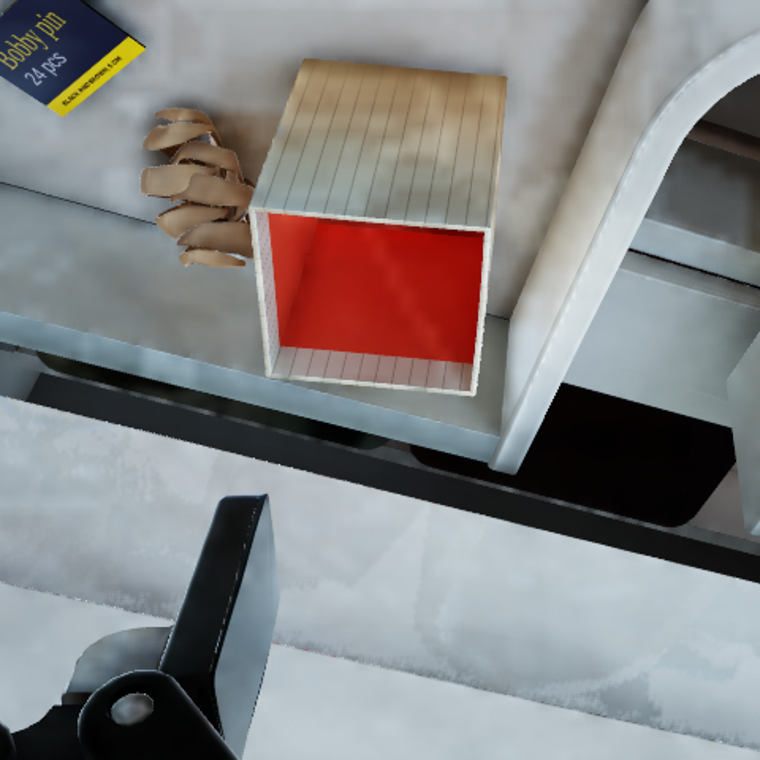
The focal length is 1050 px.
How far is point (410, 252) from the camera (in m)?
0.402
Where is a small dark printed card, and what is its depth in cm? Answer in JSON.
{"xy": [60, 59], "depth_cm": 36.7}
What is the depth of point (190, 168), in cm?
37.2
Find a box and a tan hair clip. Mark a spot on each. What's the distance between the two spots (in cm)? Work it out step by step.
Box: at (417, 146), depth: about 33.0 cm
Tan hair clip: at (192, 162), depth: about 39.5 cm
Difference in the image plane: about 8.9 cm
Depth difference = 39.5 - 33.0 = 6.5 cm
Distance = sqrt(difference in the image plane^2 + depth difference^2) = sqrt(8.9^2 + 6.5^2) = 11.0 cm
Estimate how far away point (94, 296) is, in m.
0.386
